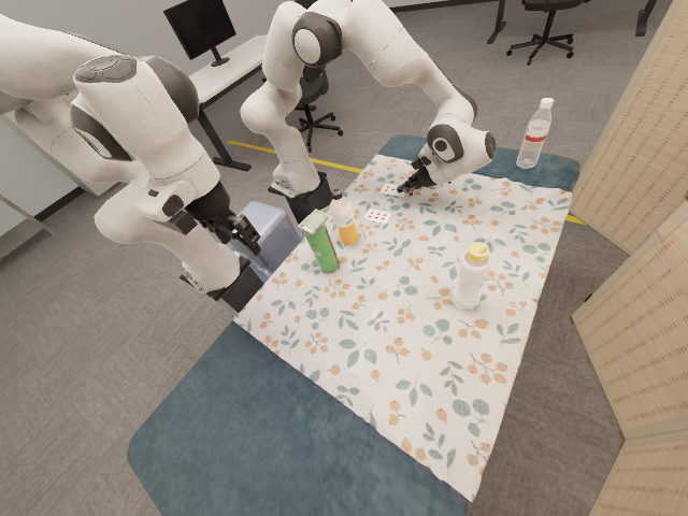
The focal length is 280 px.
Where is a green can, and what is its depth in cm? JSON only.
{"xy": [318, 248], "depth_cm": 78.5}
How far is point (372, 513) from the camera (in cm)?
52.3
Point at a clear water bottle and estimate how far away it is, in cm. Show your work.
Location: (530, 147)
Edge pixels: (524, 168), (544, 108)
Apparent size = sqrt((544 - 524)^2 + (168 - 108)^2) = 63 px
Real size: about 19.5 cm
Depth = focal length * real size / apparent size = 280 * 19.5 / 63 = 86.7 cm
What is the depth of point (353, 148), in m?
2.674
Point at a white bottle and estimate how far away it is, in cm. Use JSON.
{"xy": [469, 278], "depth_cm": 61.0}
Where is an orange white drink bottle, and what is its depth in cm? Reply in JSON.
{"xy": [349, 234], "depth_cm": 89.4}
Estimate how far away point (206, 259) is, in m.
0.842
